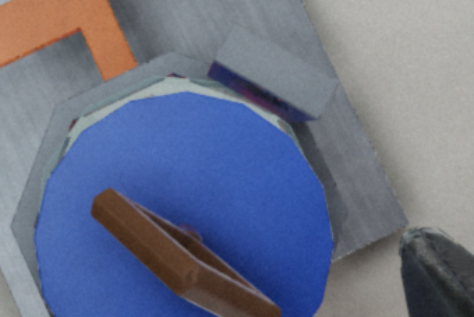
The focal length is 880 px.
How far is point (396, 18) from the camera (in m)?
0.240
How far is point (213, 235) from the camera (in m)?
0.108
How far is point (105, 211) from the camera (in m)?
0.089
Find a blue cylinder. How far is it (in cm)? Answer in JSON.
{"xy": [147, 226], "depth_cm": 8.5}
